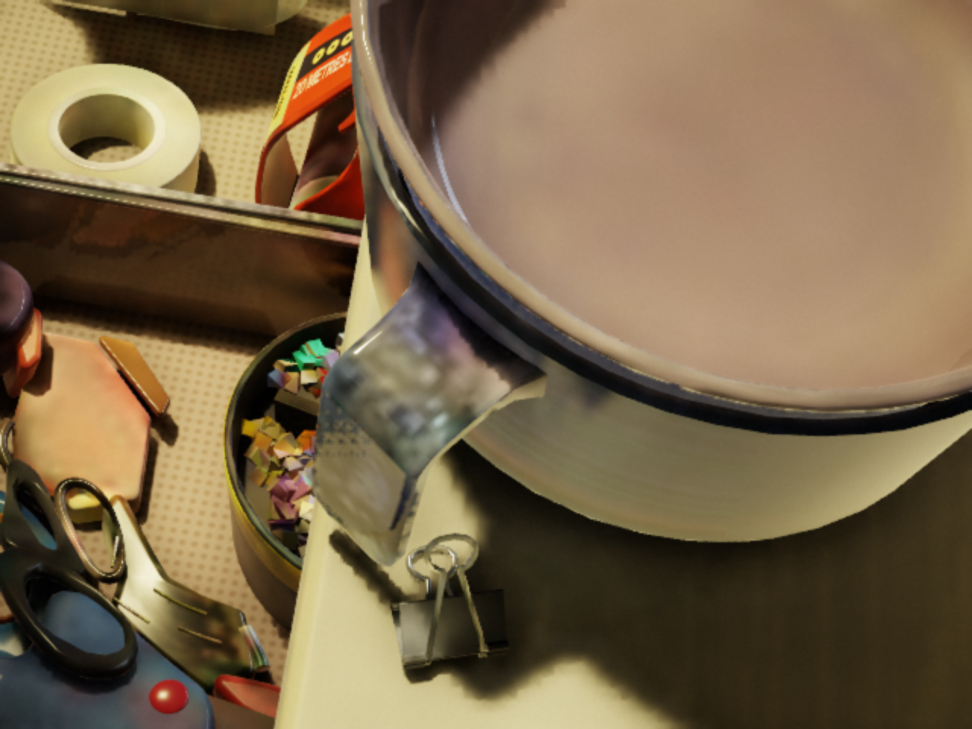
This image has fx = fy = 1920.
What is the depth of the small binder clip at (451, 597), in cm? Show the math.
True size ~ 1.6 cm
Edges: (390, 607), (504, 590)
Size in pixels = sqrt((504 - 390)**2 + (607 - 590)**2) = 115 px
Depth = focal length * true size / size in pixels = 1920 * 1.6 / 115 = 26.7 cm
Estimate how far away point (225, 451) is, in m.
0.464
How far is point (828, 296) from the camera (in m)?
0.278
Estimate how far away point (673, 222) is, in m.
0.280
